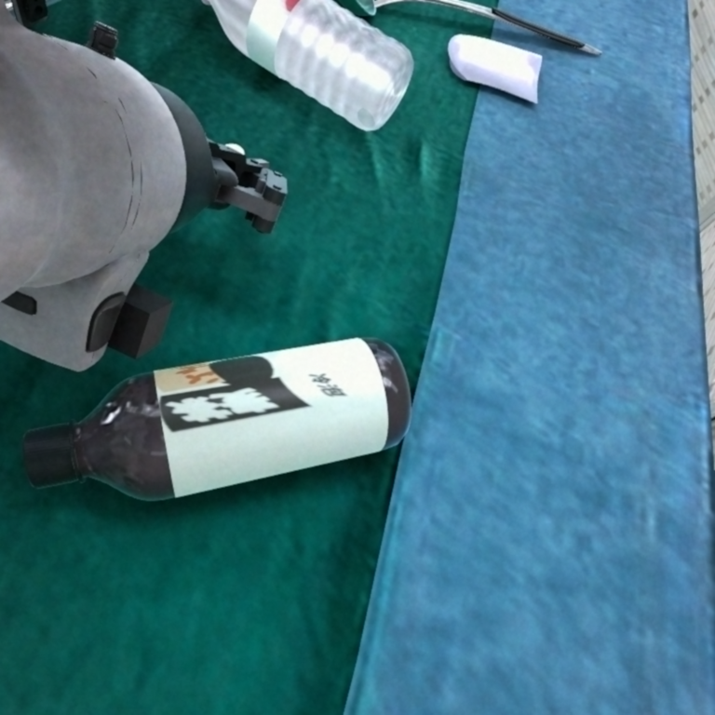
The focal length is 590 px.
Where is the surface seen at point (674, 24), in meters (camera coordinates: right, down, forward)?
(0.356, -0.374, 0.667)

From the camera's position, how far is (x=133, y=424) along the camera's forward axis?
0.896 ft

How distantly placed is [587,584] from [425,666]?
0.367ft

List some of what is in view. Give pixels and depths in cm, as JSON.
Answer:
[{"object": "clear plastic bottle", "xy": [291, 29], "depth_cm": 43.6}, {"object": "dark brown bottle", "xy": [211, 415], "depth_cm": 28.2}, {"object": "ladle", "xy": [506, 17], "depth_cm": 56.9}]

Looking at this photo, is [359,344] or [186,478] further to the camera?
[359,344]

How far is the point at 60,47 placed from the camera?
0.635 ft

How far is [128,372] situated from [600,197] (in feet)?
1.33

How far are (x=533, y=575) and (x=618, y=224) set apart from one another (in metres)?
0.31

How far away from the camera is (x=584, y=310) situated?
1.472ft

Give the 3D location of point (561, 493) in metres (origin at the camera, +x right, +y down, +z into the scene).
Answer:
(0.129, 0.086, 0.376)

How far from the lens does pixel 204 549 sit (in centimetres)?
31.6

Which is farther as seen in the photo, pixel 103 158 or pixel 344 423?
pixel 344 423

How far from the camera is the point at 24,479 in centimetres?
31.2

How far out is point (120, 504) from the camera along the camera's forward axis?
0.32m

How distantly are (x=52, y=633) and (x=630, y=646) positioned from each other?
0.31 m

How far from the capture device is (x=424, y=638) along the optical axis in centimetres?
32.0

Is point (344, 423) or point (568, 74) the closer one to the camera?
point (344, 423)

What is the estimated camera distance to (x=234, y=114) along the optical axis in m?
0.46
